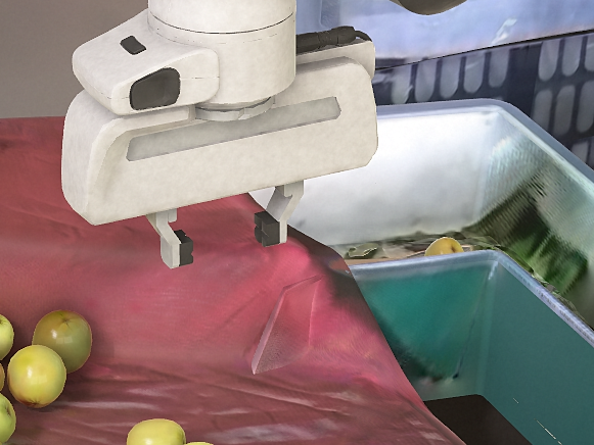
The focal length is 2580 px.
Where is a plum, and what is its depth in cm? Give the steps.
Location: (35, 379)
Opposite edges: (36, 344), (36, 408)
Apparent size = 408 - 344 = 64 px
True size ≈ 4.0 cm
Distance from the camera = focal length * true size / apparent size = 2580 * 4.0 / 64 = 161.2 cm
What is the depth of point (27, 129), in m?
1.78
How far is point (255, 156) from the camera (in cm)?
157.4
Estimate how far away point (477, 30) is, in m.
2.02
